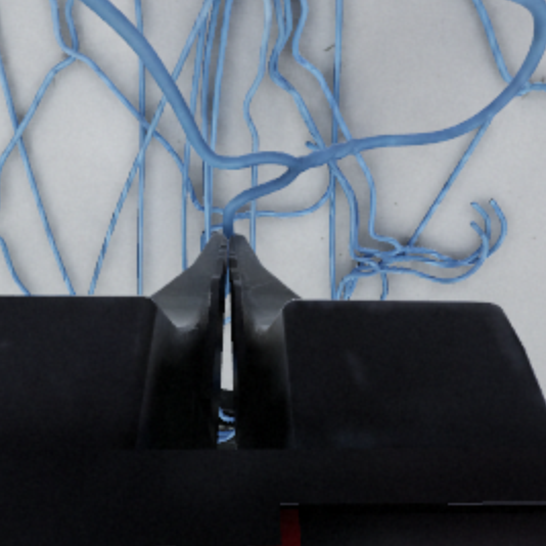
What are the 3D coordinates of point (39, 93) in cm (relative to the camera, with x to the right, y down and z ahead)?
(-15.8, -12.3, 25.2)

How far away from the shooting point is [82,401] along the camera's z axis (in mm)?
30

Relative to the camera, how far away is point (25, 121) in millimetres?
260

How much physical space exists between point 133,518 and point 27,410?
11 millimetres

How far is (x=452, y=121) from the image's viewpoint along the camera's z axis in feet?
0.912

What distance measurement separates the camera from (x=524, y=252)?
33.2 centimetres

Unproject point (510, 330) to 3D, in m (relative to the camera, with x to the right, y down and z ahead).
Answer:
(0.019, 0.004, 0.036)

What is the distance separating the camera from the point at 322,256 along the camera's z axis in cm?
33.1

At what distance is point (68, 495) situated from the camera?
0.085 ft

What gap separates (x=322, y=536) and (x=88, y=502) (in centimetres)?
1.4

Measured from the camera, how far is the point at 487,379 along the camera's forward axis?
3.4 cm

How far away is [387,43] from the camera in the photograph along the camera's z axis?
9.89 inches

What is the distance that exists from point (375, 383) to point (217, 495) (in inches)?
0.54

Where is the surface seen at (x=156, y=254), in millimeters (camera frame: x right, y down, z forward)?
(-97, -18, 328)

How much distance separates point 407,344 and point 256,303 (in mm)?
51

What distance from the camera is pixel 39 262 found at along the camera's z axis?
33.1 centimetres
